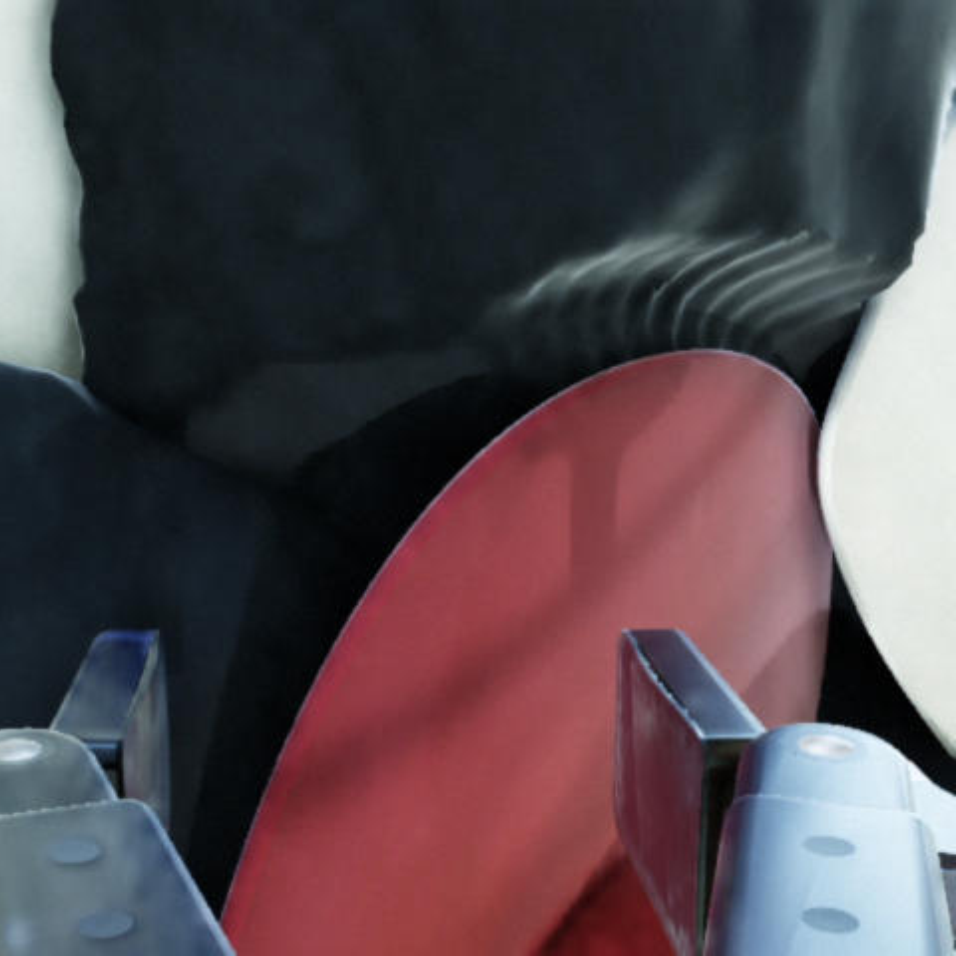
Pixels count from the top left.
To point right at the spot at (x=817, y=106), the image-frame shift for the gripper is up.
The left/right gap between the gripper fingers and the spot at (x=817, y=106) measures 2.3 in to the right.
The end effector reaches the spot at (x=469, y=753) with its fingertips after moving 0.4 in to the right, 0.3 in down and 0.5 in forward.
The spot at (x=943, y=486) appears at a camera distance of 10.2 in.
